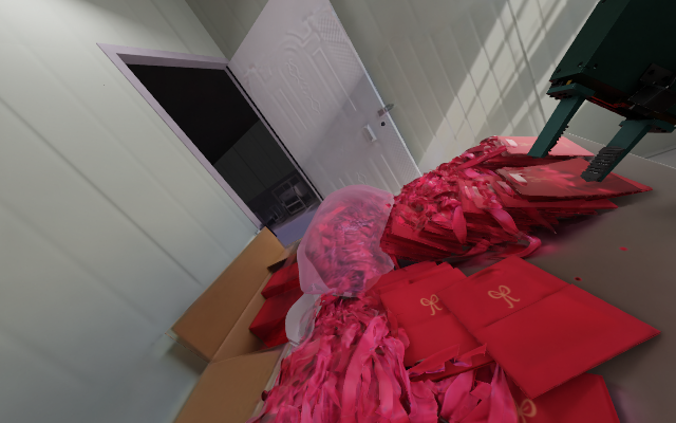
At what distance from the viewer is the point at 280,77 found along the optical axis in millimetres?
1535

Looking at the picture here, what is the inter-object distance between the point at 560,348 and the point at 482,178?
34.7cm

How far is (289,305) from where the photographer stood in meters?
0.83

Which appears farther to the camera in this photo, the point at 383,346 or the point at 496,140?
the point at 496,140

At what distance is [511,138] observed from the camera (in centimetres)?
55.3

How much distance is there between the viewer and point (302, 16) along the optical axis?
129.4 centimetres

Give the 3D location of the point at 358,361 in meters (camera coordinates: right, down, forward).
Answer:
(0.025, 0.180, 0.255)

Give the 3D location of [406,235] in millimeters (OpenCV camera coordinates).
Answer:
(138, 48, 429)

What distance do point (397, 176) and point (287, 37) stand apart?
3.905 feet

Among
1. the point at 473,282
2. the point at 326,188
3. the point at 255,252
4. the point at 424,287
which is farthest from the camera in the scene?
the point at 326,188

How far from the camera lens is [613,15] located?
226 millimetres

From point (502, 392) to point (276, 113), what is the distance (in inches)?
74.36

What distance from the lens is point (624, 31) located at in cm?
22.4

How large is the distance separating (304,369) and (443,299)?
0.24 metres

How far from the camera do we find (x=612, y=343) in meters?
0.21

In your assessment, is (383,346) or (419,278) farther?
(419,278)

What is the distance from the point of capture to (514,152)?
468 millimetres
